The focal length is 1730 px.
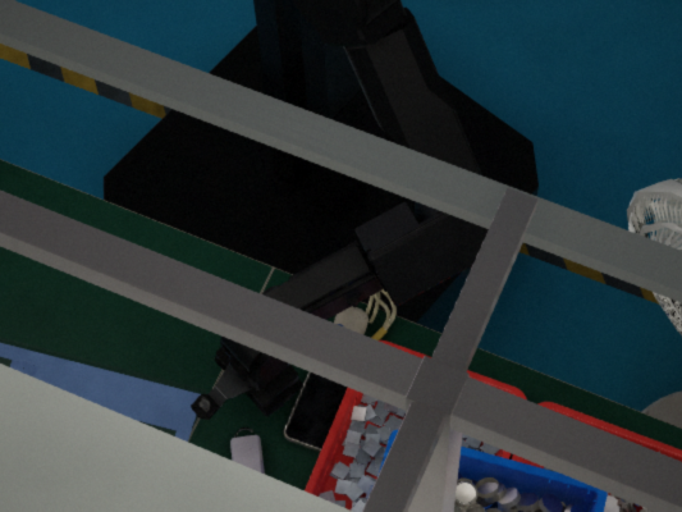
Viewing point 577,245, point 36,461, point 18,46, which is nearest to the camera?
point 577,245

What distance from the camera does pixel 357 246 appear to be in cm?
222.5

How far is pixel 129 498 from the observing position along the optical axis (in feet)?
6.112

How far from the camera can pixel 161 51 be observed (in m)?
3.470

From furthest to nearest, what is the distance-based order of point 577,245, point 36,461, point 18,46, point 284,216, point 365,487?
point 284,216 → point 365,487 → point 36,461 → point 18,46 → point 577,245

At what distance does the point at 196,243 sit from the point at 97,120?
95.4cm

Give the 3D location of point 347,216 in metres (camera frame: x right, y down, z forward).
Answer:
(0.011, -0.069, 3.036)

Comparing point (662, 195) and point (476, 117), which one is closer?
point (662, 195)

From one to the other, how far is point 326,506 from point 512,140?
1364 mm

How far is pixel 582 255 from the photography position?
4.788 ft

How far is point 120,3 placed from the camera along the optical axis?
3.521 meters

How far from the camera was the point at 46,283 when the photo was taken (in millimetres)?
2508

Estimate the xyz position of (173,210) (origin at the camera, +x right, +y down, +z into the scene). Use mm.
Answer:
(-296, -80, 3051)

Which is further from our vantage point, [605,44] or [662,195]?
[605,44]

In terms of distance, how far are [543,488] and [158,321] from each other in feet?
1.983

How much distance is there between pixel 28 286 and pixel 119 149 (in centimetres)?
91.0

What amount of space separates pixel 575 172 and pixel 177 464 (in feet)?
5.356

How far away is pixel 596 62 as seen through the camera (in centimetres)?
343.3

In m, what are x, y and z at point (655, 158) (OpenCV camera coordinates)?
(0.609, -0.189, 3.341)

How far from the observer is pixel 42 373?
244.9 centimetres

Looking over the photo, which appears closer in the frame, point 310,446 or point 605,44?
point 310,446

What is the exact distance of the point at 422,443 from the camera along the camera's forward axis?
4.536 ft

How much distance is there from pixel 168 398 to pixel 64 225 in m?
0.985
